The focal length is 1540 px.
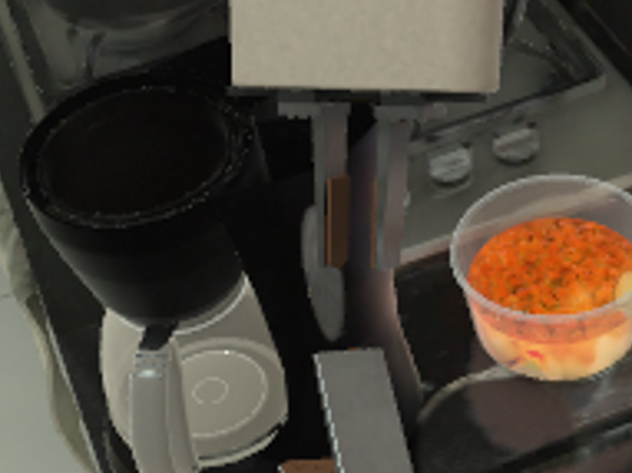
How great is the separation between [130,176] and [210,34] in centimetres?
54.4

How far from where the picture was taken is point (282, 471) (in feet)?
2.153

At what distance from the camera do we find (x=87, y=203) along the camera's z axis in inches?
41.23

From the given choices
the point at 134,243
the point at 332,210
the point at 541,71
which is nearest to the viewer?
the point at 332,210

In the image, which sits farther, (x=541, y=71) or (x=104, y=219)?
(x=541, y=71)

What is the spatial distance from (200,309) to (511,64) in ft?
1.856

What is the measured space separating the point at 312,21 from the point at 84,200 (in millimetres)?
287

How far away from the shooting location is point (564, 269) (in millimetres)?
1224

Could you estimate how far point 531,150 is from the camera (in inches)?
53.98

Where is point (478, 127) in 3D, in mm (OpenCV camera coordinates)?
(148, -99, 1414)

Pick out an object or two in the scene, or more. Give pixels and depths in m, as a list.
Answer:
- black round container (143,153): 1.067 m

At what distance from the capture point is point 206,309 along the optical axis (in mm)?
1039

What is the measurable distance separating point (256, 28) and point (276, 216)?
0.166m

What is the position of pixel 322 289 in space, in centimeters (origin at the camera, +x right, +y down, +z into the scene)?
(0.4, 3.5, 101.6)

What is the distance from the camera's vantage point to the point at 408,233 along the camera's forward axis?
52.55 inches

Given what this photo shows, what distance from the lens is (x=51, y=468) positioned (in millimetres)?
2417

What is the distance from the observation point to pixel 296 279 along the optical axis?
3.302ft
